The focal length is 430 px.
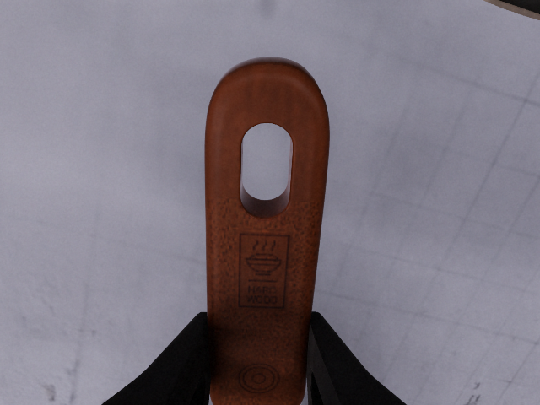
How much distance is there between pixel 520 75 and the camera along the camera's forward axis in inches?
5.80

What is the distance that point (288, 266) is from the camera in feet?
0.31

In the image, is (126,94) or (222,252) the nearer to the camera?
(222,252)

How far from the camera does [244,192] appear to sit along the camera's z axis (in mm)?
94

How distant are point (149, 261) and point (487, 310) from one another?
5.66 inches

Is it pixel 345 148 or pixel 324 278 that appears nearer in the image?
pixel 345 148

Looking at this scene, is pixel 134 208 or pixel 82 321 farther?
pixel 82 321

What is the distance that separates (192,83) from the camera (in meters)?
0.15

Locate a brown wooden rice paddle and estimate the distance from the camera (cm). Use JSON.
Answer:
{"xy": [269, 256], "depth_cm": 9.4}

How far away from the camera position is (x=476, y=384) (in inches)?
7.97

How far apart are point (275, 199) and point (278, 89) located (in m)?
0.03

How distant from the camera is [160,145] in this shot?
15.5 cm

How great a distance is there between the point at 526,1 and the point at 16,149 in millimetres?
648

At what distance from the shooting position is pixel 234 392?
113 millimetres

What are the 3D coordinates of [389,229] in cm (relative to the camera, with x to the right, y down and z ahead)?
(4.7, 1.1, 17.0)

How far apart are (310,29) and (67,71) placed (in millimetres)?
82

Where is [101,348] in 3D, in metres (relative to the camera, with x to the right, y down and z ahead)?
(-0.074, 0.065, 0.191)

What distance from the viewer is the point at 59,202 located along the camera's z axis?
16.3 centimetres
